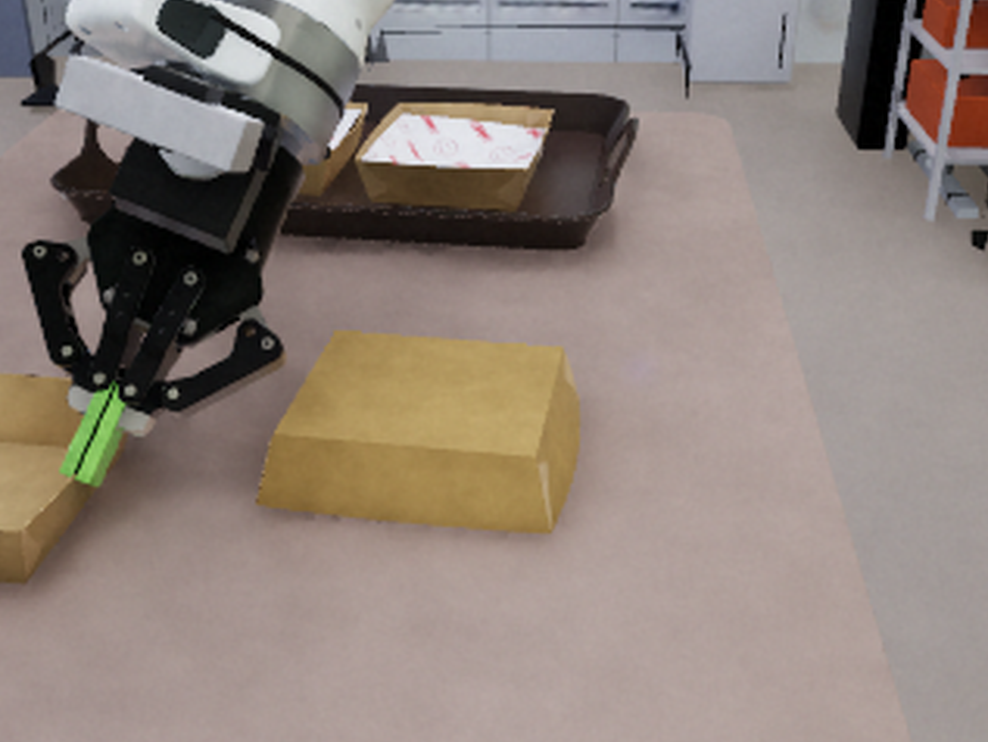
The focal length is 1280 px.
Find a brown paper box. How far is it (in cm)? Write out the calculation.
Pixel: (416, 409)
Edge pixels: (281, 419), (579, 442)
Span in the image = √((579 - 281)² + (442 - 419)²) = 299 px
Physical span ≈ 14.8 cm
Distance from the camera = focal length · physical span / span in the image = 1280 · 14.8 / 299 = 63.4 cm
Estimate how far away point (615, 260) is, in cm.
85.8
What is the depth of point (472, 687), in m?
0.498
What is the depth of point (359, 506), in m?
0.595
